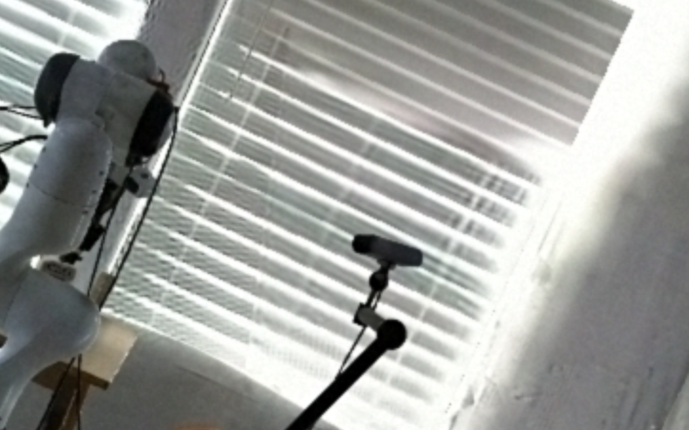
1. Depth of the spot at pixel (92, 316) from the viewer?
325 cm.
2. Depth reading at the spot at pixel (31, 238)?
320 cm.
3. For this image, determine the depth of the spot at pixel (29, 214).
319 cm.
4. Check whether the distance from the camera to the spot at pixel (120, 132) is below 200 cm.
No.
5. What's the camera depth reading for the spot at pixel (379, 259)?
350 cm.
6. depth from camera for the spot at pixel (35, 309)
322 cm.
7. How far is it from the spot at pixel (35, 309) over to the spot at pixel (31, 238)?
11 cm.
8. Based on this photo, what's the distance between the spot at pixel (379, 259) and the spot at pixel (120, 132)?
51 cm.
